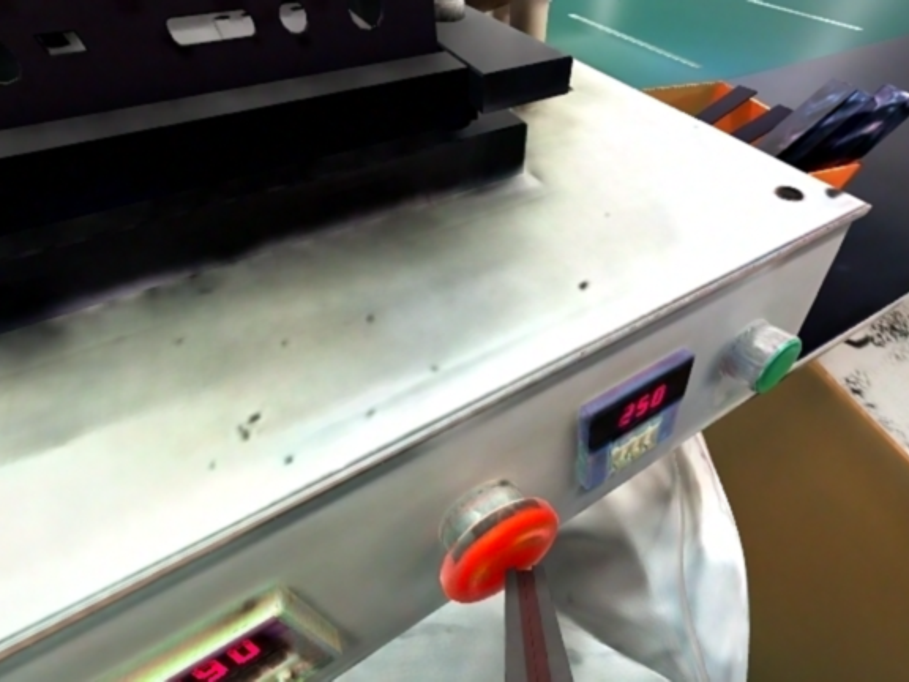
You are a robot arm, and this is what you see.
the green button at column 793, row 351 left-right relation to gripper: Right.
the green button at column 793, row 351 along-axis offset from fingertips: 0.05 m.
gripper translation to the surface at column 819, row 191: 0.13 m right, 0.14 m up, 0.06 m forward.
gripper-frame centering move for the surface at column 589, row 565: 0.07 m right, 0.11 m down.
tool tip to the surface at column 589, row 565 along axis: 0.16 m.
